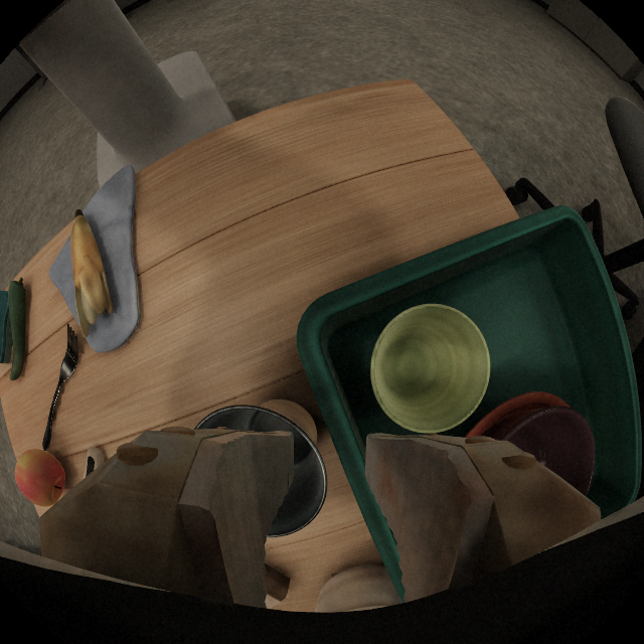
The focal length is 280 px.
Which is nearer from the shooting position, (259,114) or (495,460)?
(495,460)

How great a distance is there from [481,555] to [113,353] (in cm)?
32.4

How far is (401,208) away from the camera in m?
0.248

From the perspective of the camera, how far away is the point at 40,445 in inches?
9.02

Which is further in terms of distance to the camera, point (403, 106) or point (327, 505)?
point (403, 106)

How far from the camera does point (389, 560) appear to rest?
13.9 cm

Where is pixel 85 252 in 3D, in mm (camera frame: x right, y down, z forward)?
(-248, -73, 218)

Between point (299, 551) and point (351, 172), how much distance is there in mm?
376

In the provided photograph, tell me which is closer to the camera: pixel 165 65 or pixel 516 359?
pixel 516 359

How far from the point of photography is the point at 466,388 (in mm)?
180

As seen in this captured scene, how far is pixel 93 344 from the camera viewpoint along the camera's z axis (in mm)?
234

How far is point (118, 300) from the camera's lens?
0.239 m

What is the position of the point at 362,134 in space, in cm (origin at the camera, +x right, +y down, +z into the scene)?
(4.5, -20.6, 26.2)

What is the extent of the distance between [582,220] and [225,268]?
1.087 ft

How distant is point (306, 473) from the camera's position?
18.0 cm

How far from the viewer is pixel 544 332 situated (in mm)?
223

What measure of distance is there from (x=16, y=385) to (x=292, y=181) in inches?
19.47
